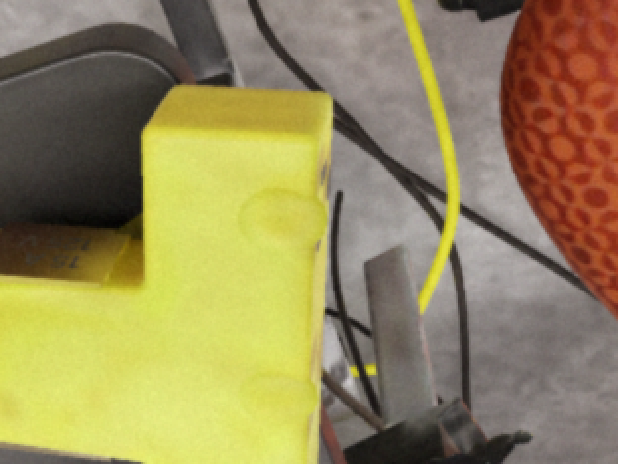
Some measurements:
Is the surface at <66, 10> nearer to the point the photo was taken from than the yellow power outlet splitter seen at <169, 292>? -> No.
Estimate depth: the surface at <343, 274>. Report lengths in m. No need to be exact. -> It's about 1.17 meters away.
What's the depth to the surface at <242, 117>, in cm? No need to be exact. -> The depth is 24 centimeters.
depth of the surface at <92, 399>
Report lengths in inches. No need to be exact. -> Approximately 10 inches.
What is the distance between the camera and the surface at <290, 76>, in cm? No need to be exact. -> The camera is 108 centimeters from the surface at <290, 76>.
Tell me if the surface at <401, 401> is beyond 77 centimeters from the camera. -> No.
